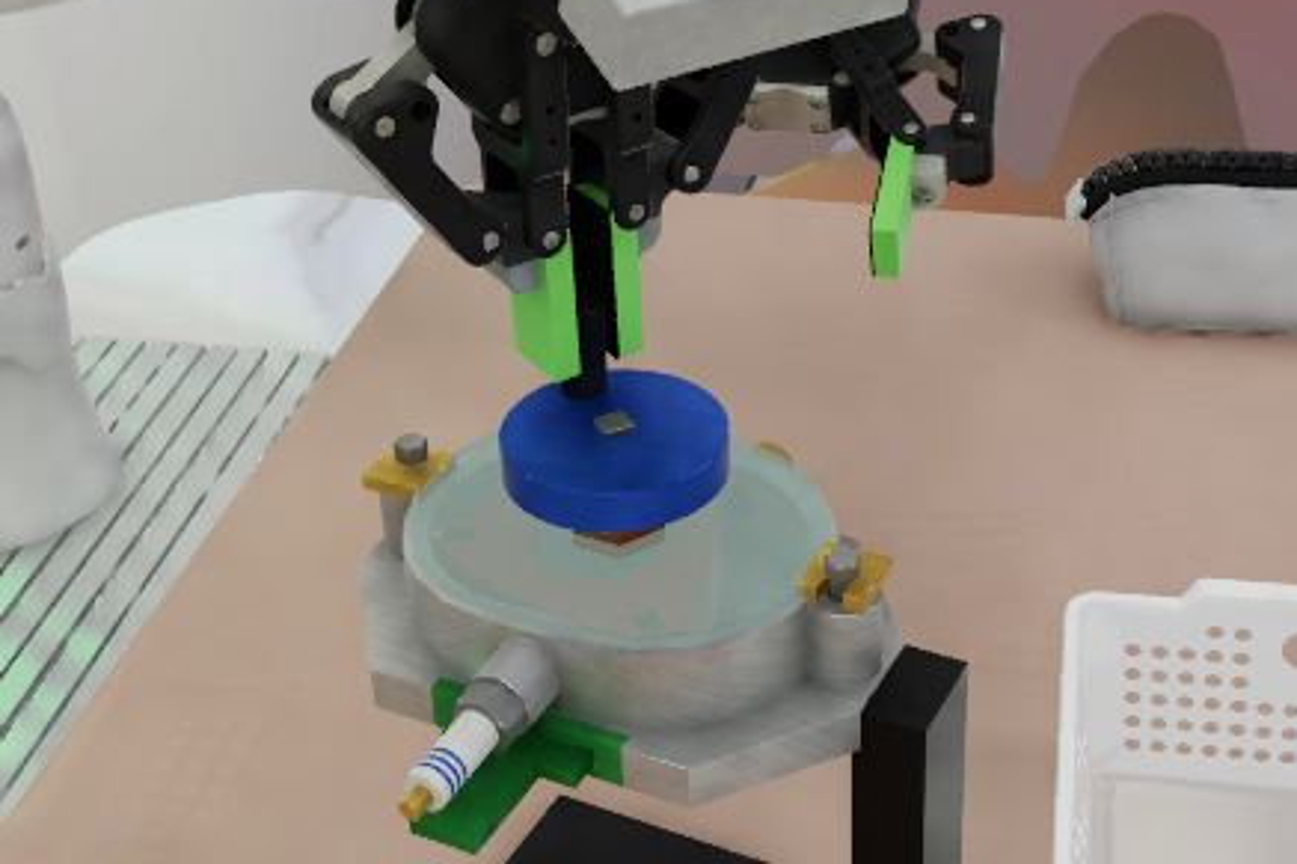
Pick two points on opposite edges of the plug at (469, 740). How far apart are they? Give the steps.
Actual size ≈ 4.3 cm
Opposite edges: (406, 819), (507, 693)
Size in the image = √((507 − 406)² + (819 − 693)²) = 161 px
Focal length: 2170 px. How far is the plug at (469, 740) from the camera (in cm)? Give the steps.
Distance = focal length × actual size / size in the image = 2170 × 4.3 / 161 = 58.0 cm
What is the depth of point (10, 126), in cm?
110.5
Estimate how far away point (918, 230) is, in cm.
119.2
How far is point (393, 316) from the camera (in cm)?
112.0
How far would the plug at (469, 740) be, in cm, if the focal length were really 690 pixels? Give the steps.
Distance = focal length × actual size / size in the image = 690 × 4.3 / 161 = 18.4 cm
